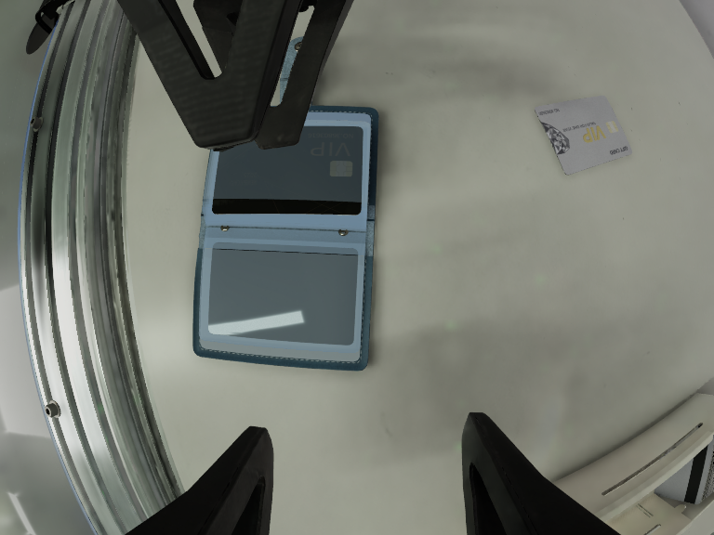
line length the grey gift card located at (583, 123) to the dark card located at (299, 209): 21.7 cm
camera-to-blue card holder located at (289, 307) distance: 18.4 cm
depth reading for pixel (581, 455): 18.6 cm
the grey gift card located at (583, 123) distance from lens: 19.9 cm
